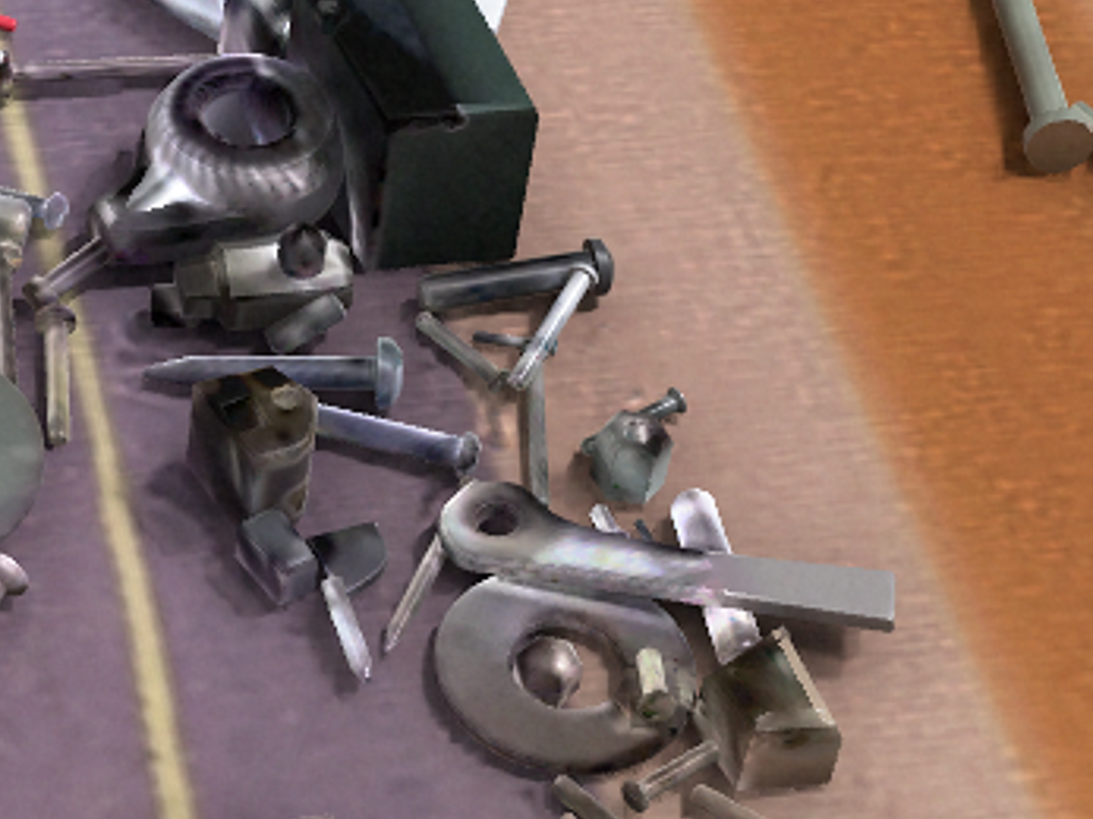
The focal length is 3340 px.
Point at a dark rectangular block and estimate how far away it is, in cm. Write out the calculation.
Position in the image: (448, 102)
Edge pixels: (340, 135), (522, 85)
Apparent size = sqrt((522 - 340)^2 + (135 - 85)^2) = 189 px
Real size: about 2.1 cm
Depth = focal length * real size / apparent size = 3340 * 2.1 / 189 = 37.1 cm
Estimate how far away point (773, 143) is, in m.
0.388
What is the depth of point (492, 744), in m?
0.320
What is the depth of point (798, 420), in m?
0.357
